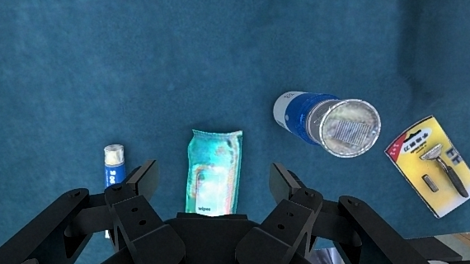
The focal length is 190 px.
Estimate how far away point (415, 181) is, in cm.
35.2
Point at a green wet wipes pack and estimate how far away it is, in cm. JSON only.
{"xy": [225, 155], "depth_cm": 31.1}
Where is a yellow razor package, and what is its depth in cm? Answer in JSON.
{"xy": [432, 173], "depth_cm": 34.8}
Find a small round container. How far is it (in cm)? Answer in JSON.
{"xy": [315, 120], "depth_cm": 20.1}
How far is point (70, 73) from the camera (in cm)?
32.6
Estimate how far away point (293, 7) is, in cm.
30.2
